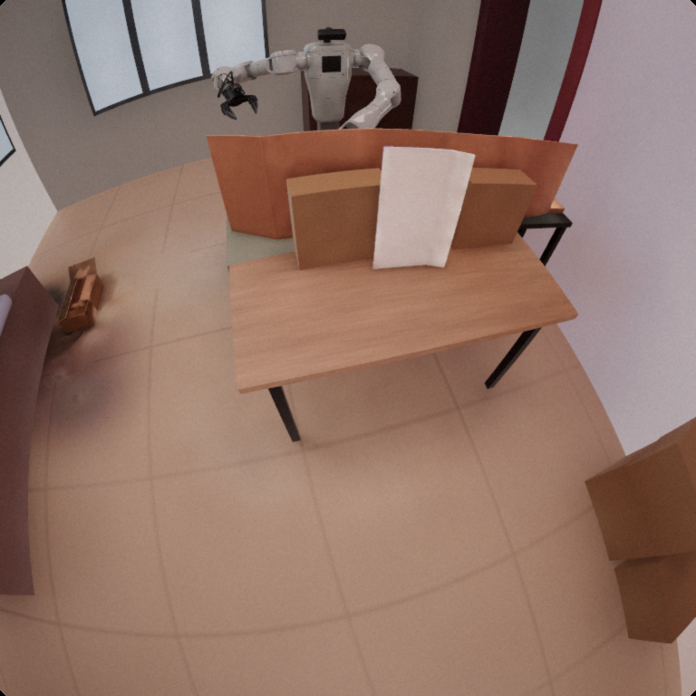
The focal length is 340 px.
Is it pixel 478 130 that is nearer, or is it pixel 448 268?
pixel 448 268

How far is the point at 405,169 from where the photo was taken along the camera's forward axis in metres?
0.820

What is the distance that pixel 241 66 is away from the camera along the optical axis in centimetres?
117.5

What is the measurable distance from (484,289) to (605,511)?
1.343 m

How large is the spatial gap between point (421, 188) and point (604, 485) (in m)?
1.614

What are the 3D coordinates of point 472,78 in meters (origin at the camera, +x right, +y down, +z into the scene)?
(0.968, -2.094, 1.895)

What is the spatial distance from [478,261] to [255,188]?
2.795 ft

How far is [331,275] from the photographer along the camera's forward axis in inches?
43.73

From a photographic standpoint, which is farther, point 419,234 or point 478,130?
point 478,130

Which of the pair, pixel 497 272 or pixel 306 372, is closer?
pixel 306 372

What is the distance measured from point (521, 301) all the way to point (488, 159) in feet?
1.769

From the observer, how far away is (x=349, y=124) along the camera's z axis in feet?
3.831

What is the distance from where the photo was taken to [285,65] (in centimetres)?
110.1

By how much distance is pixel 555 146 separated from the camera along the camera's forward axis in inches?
40.70

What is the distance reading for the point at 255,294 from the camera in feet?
3.484

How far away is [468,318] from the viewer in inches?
40.47

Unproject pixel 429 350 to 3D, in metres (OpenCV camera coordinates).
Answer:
(0.238, 0.007, 0.970)

